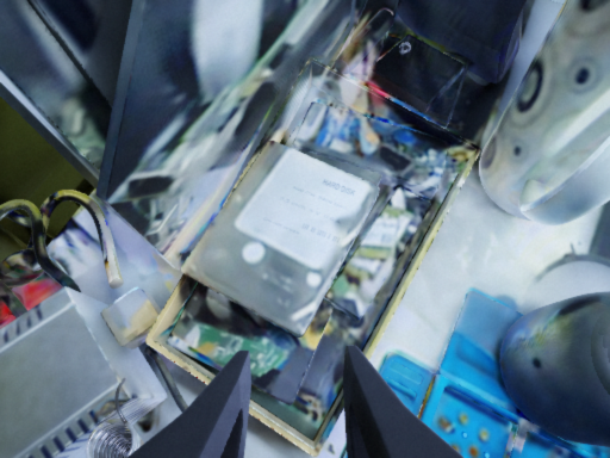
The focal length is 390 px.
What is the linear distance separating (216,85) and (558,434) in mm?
225

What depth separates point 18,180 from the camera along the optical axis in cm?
83.5

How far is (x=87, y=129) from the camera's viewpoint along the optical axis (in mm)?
169

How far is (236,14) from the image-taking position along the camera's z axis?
17.0cm

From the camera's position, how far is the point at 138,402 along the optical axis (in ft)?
0.568

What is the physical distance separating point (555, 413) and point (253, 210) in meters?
0.164

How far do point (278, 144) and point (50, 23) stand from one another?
0.116 meters

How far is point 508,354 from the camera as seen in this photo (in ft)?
0.644

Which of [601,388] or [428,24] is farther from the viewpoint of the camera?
[428,24]

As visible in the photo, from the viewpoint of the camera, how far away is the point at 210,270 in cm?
19.3

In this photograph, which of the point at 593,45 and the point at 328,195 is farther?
the point at 328,195

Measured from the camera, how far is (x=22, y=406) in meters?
0.158

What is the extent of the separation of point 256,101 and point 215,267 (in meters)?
0.098

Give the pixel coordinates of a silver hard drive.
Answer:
(282, 279)

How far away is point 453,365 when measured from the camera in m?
0.209

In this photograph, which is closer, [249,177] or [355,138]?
[249,177]

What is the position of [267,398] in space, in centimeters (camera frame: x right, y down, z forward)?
(-1.9, 8.4, 19.5)

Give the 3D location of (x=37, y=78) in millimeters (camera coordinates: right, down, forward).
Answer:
(-96, -54, 141)
